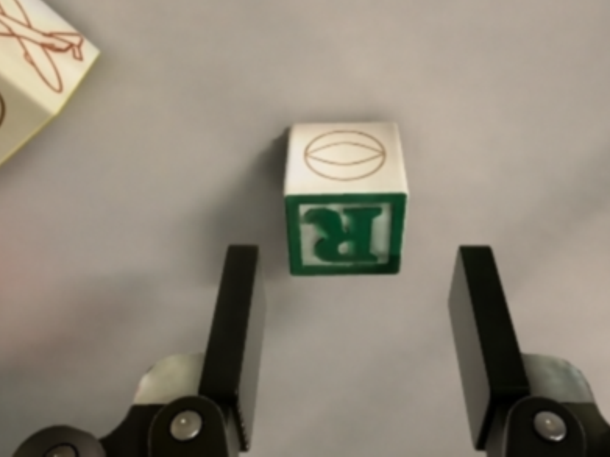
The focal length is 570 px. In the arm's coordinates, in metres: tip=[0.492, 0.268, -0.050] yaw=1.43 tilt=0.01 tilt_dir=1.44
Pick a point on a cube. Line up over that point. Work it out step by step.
Cube: pixel (345, 186)
Where the gripper would land: (357, 234)
Offset right in the image ≈ -0.003 m
Offset up in the image ≈ 0.014 m
Image right, in the arm's axes = (cos(yaw), sin(yaw)) = (cos(1.43), sin(1.43)) = (0.140, 0.990)
Image up, in the arm's axes = (-sin(yaw), cos(yaw)) = (-0.990, 0.140)
Move = offset right × image right + offset up × image up = -0.003 × (0.140, 0.990) + 0.014 × (-0.990, 0.140) = (-0.014, -0.001) m
New position = tip + move = (0.492, 0.268) + (-0.014, -0.001) = (0.478, 0.267) m
Length of the move = √((-0.014)² + (-0.001)²) = 0.014 m
Already lined up (within 0.02 m)? 0.014 < 0.02, so yes
